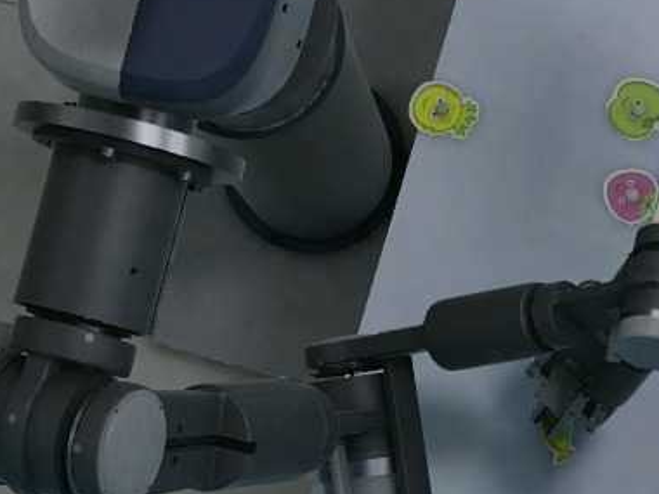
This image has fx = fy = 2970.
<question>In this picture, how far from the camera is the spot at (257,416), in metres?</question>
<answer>2.3</answer>
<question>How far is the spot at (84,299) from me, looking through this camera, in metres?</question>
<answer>2.1</answer>
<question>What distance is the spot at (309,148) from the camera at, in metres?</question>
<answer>2.8</answer>
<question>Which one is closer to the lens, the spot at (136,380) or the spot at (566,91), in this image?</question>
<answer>spot at (566,91)</answer>
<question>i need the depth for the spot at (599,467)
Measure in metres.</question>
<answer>2.6</answer>
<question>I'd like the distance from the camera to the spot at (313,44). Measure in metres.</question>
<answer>2.5</answer>
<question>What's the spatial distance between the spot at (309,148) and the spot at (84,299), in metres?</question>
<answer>0.7</answer>
